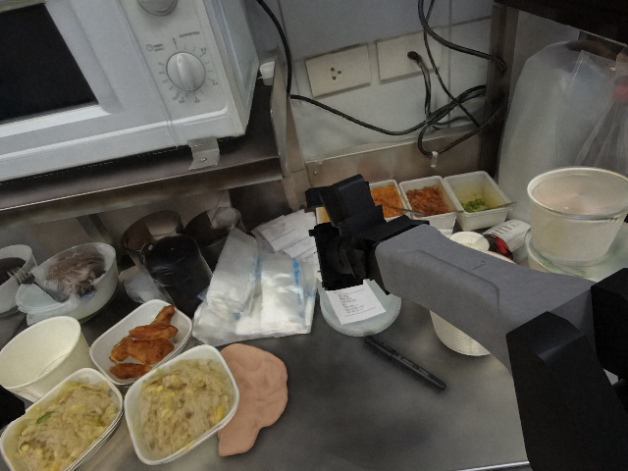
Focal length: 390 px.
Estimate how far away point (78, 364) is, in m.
0.650
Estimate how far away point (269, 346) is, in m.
0.662
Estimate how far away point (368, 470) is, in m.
0.488
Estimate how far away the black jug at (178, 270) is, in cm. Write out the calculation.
Real span ≈ 13.8 cm
Edge pixels: (161, 237), (197, 306)
Span in pixels = √((197 - 161)² + (306 - 237)²) = 78 px
Distance = focal length × real span / span in pixels = 390 × 13.8 / 78 = 69.0 cm
